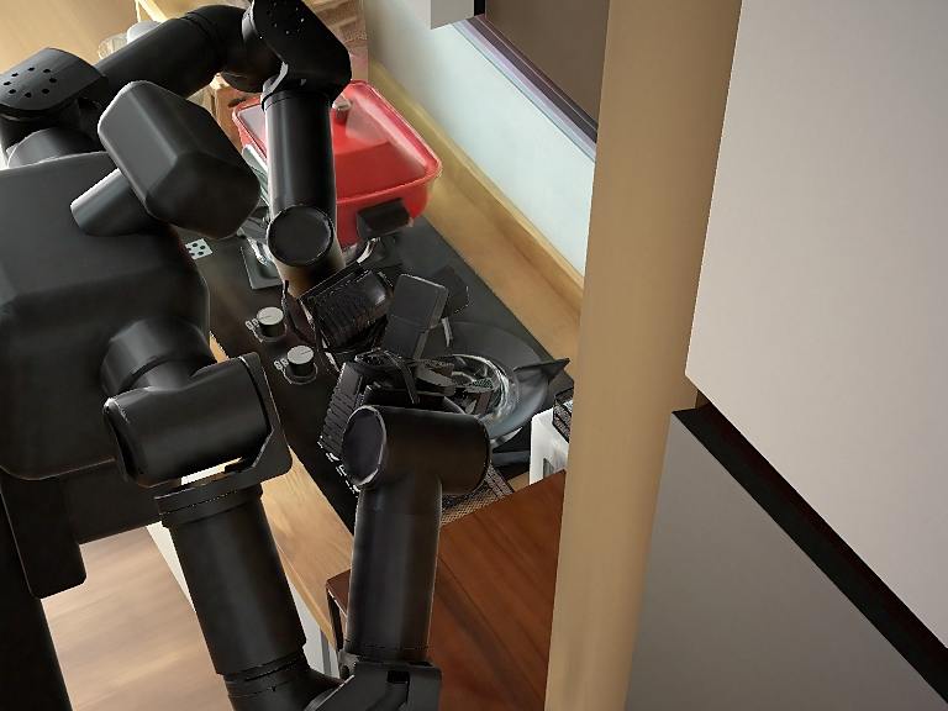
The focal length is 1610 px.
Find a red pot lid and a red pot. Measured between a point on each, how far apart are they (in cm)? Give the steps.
Red pot lid: at (385, 151), depth ≈ 233.6 cm
Red pot: at (388, 212), depth ≈ 231.2 cm
Difference across the image ≈ 9.2 cm
Depth difference = 233.6 - 231.2 = 2.4 cm
Straight-line distance = √(difference across the image² + depth difference²) = √(9.2² + 2.4²) = 9.5 cm
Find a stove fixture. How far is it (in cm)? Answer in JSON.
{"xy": [527, 379], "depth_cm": 222.6}
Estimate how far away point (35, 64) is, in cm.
167.9
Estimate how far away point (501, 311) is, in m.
2.377
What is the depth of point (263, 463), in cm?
140.1
